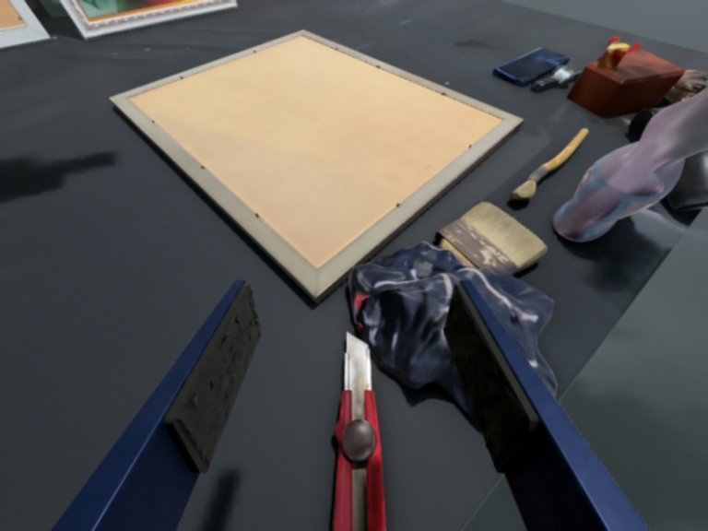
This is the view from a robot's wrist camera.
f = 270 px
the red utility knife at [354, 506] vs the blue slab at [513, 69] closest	The red utility knife.
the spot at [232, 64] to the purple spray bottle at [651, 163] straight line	0.588 m.
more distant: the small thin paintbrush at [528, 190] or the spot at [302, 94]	The spot at [302, 94].
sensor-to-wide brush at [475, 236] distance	0.263 m.
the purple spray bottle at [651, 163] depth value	0.212 m.
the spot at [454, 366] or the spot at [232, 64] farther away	The spot at [232, 64].
